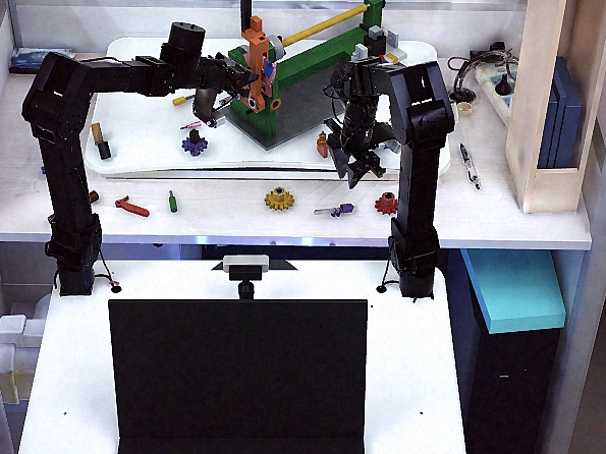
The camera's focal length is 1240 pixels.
Question: What's the depth of the orange bracket at (249, 29) in this frame? Use a full sentence.
Answer: From where the picture was taken, the orange bracket at (249, 29) is about 2.33 m away.

Question: What's the depth of the red gear at (386, 207) in this frame? Use a full sentence.
Answer: From where the picture was taken, the red gear at (386, 207) is about 2.39 m away.

Question: What's the depth of the point at (530, 426) in this frame? Use a full sentence.
Answer: From where the picture was taken, the point at (530, 426) is about 2.77 m away.

Question: What's the depth of the yellow gear at (278, 200) in this frame? Use a full sentence.
Answer: From where the picture was taken, the yellow gear at (278, 200) is about 2.39 m away.

Question: What's the depth of the point at (553, 1) in this frame? Use a full sentence.
Answer: From where the picture was taken, the point at (553, 1) is about 2.12 m away.

Question: What's the depth of the point at (547, 34) in this frame? Use a full sentence.
Answer: From where the picture was taken, the point at (547, 34) is about 2.17 m away.

Question: Could you tell me how far apart the red gear at (386, 207) and the yellow gear at (278, 200) really are? Use a full sentence.
Answer: The yellow gear at (278, 200) lies at a distance from the red gear at (386, 207) of about 0.21 m.

Question: The point at (147, 209) or the point at (451, 62): which one is nearer the camera? Use a full sentence.
Answer: In the depth comparison of the point at (147, 209) and the point at (451, 62), the closer one is the point at (147, 209).

